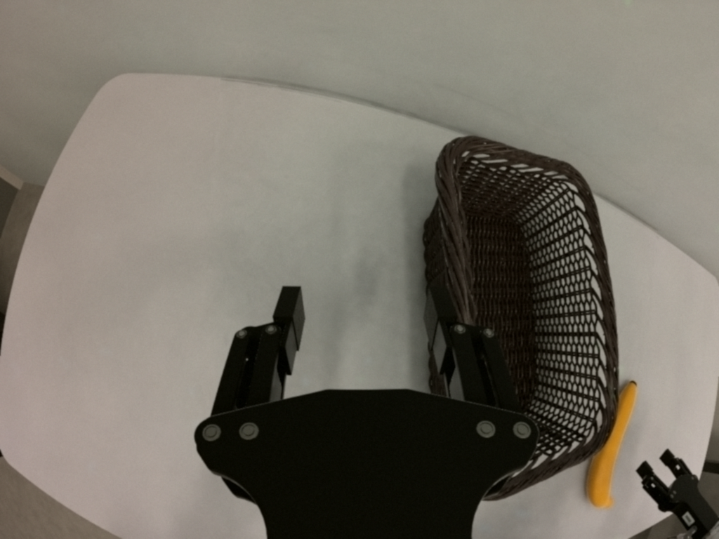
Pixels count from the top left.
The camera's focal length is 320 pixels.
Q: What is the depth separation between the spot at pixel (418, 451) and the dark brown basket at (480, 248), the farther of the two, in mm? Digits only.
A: 269
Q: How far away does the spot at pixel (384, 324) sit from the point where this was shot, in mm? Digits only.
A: 307
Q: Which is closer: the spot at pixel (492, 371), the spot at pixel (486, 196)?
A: spot at pixel (492, 371)
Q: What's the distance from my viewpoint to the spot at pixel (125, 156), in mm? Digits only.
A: 299
